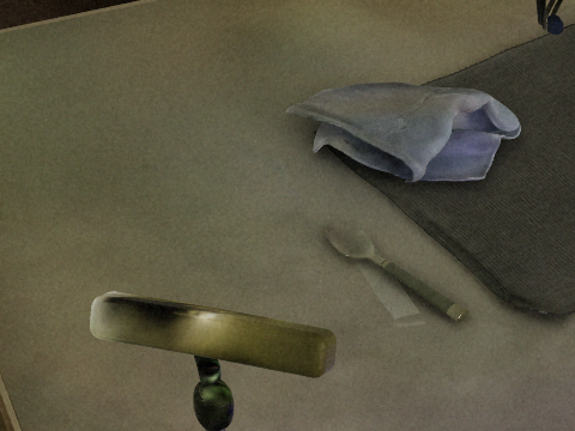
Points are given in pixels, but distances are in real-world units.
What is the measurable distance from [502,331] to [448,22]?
44.0cm

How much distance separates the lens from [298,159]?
2.789 m

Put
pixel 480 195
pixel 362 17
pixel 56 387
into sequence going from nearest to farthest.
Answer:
1. pixel 56 387
2. pixel 480 195
3. pixel 362 17

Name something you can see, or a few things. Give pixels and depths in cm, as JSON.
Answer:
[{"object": "utensil", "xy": [352, 248], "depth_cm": 268.9}, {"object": "blue cloth", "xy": [460, 131], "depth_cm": 276.6}]

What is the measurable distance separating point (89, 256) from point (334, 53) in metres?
0.359

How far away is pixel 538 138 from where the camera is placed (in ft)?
9.178

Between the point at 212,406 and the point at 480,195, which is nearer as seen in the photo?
the point at 212,406

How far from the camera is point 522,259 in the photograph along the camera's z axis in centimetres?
266.8

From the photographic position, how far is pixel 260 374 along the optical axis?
2572 millimetres

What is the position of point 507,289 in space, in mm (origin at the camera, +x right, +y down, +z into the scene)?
(187, 63, 2638)

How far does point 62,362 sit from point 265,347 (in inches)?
20.39

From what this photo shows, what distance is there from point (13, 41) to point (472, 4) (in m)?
0.438

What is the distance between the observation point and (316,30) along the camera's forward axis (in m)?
2.938

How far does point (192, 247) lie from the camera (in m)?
2.699

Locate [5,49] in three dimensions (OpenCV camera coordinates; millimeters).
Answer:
(-266, -156, 2929)

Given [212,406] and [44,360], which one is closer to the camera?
[212,406]

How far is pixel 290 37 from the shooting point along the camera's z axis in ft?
9.615

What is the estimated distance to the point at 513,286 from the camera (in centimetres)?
264.0
